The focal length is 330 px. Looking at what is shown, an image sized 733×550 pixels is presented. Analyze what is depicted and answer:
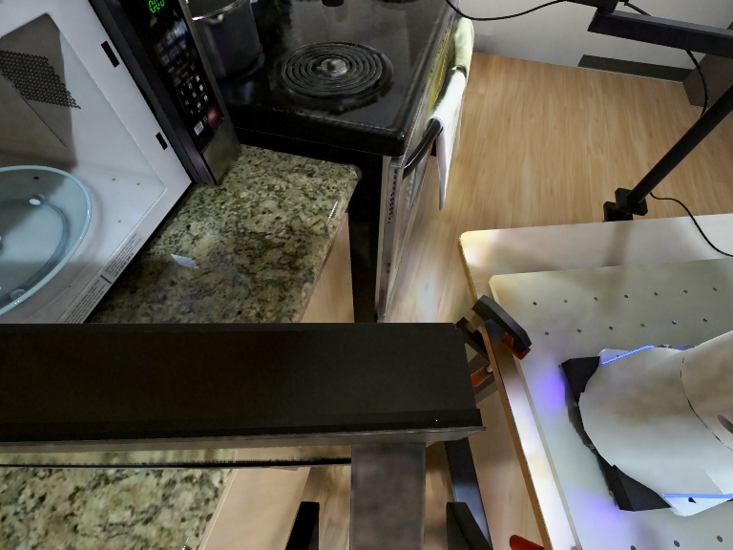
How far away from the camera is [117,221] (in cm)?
41.8

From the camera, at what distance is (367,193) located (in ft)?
2.016

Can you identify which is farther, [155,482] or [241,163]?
[241,163]

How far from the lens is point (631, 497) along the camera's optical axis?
36.6 cm

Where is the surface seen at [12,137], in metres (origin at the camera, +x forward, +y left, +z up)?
(0.449, 0.492, 0.192)

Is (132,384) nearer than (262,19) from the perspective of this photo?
Yes

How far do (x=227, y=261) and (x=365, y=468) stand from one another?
40.7 centimetres

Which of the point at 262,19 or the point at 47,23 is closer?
the point at 47,23

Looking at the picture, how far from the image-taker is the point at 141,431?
0.081 m

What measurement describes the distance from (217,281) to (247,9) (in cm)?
46.7

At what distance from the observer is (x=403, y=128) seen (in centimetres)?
51.1

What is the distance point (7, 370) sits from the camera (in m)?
0.088

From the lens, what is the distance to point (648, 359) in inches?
14.33

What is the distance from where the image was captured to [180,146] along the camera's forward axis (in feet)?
1.442

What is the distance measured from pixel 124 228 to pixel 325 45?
509mm

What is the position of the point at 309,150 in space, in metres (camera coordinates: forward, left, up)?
(0.567, 0.100, 0.217)

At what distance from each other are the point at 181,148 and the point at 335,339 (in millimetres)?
465

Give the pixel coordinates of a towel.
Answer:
(449,102)
